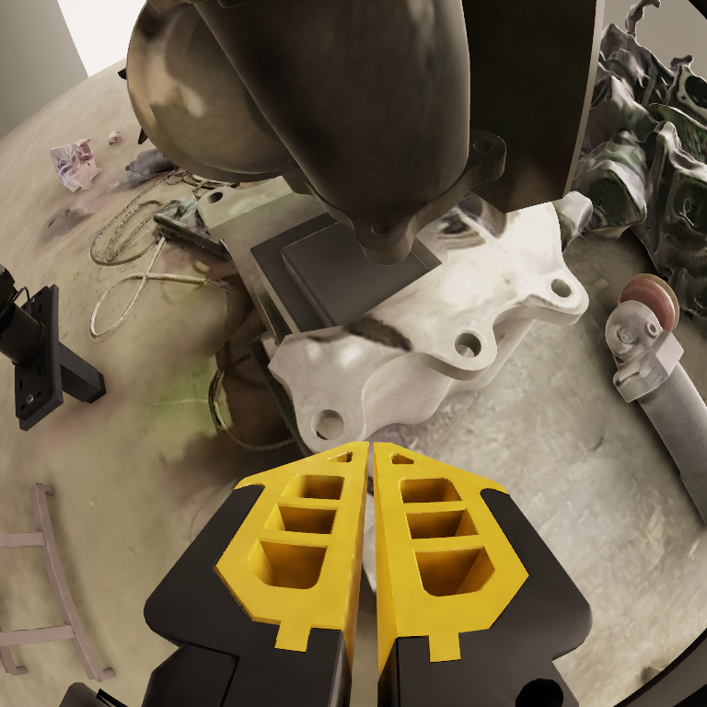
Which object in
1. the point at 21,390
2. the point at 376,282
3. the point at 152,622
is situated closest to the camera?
the point at 152,622

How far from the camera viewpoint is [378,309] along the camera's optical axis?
0.163m

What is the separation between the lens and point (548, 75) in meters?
0.080

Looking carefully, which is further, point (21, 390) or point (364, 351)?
point (21, 390)

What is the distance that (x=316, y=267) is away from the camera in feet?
0.597

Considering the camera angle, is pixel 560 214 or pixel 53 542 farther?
pixel 53 542

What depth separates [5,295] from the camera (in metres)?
0.239

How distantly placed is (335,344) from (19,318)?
41.1 cm

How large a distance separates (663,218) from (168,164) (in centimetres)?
97.2

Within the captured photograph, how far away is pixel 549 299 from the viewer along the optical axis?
16.2cm

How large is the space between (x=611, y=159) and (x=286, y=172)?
0.389 metres

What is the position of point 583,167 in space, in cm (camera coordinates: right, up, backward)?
(27.4, 22.2, -30.9)

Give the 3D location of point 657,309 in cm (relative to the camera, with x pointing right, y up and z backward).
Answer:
(30.6, 4.4, -25.3)

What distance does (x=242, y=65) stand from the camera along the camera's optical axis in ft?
0.212

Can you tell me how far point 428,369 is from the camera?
0.177 metres

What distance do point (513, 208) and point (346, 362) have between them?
11.7 centimetres

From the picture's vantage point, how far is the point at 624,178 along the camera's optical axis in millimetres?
262
